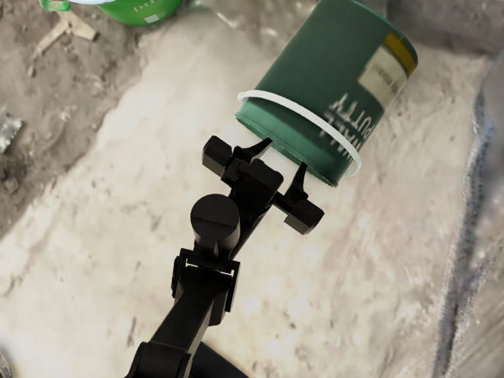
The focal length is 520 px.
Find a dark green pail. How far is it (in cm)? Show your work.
Pixel: (362, 69)
Endpoints: (282, 50), (380, 120)
Size in the image = sqrt((380 - 282)^2 + (120 - 50)^2) = 120 px
True size ≈ 16.1 cm
Distance from the camera = focal length * true size / size in the image = 520 * 16.1 / 120 = 69.8 cm
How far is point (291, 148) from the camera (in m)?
0.647
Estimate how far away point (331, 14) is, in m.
0.666
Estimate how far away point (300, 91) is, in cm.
65.2
